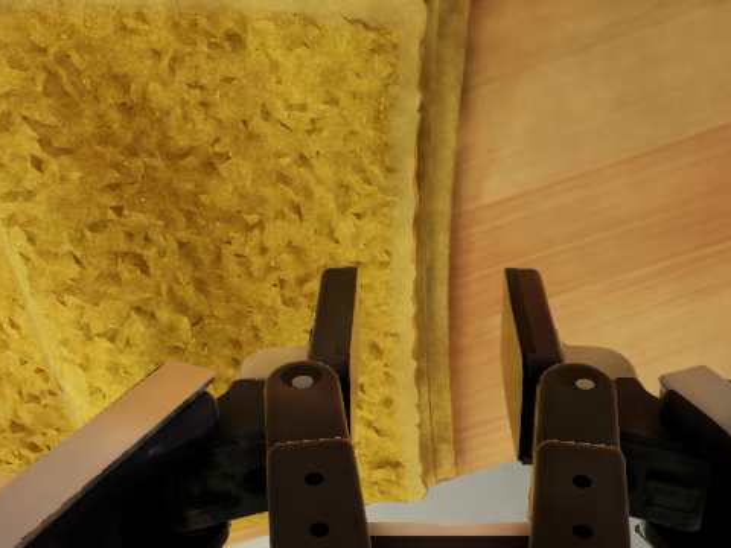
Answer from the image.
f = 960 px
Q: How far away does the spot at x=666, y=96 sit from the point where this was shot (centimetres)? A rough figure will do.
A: approx. 23 centimetres
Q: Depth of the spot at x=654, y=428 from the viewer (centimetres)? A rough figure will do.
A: approx. 14 centimetres
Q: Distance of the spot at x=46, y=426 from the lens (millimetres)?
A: approx. 261 millimetres
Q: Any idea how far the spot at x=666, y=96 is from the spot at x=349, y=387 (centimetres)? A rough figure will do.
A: approx. 12 centimetres
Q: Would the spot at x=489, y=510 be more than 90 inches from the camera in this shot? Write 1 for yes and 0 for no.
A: 0
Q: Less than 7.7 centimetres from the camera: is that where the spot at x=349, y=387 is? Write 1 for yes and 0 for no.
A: 0
